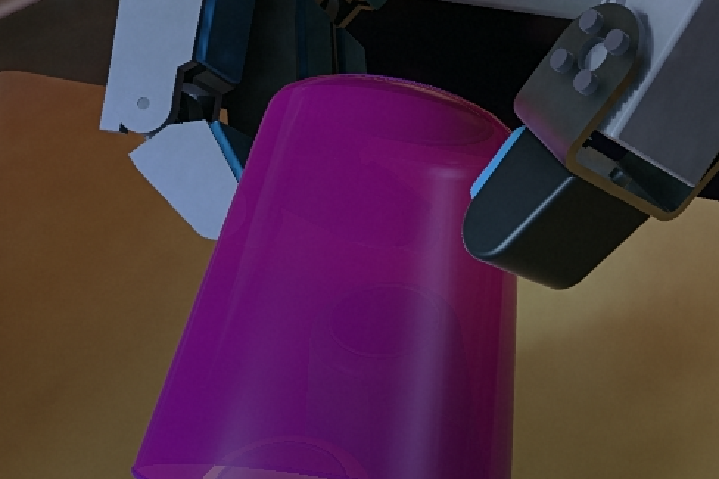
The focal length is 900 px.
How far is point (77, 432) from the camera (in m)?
0.403
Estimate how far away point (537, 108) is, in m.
0.156
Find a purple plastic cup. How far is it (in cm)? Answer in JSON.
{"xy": [373, 380], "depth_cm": 15.6}
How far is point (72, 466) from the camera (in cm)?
38.6
